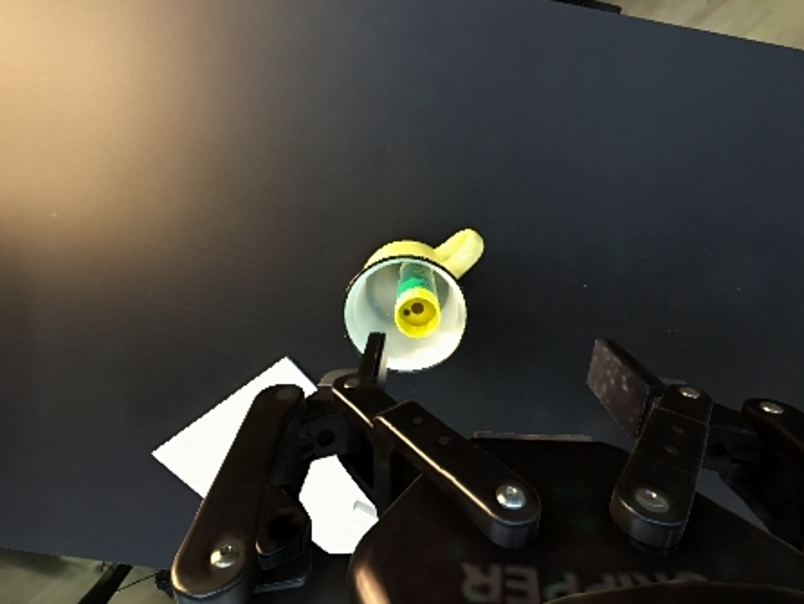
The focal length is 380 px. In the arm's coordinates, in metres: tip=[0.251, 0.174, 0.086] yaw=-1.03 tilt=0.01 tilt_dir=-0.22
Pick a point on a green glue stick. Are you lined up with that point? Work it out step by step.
Green glue stick: pixel (420, 287)
Where the gripper would land: (455, 273)
Offset right in the image ≈ -0.026 m
Offset up in the image ≈ -0.002 m
Image right, in the arm's axes = (cos(yaw), sin(yaw)) = (cos(-1.03), sin(-1.03)) = (0.515, -0.857)
Image up, in the arm's axes = (-sin(yaw), cos(yaw)) = (0.857, 0.515)
Move = offset right × image right + offset up × image up = -0.026 × (0.515, -0.857) + (-0.002) × (0.857, 0.515) = (-0.015, 0.021) m
New position = tip + move = (0.251, 0.174) + (-0.015, 0.021) = (0.236, 0.195) m
Distance to move = √((-0.015)² + 0.021²) = 0.026 m
Lined up (within 0.02 m)? 0.026 ≥ 0.02, so no
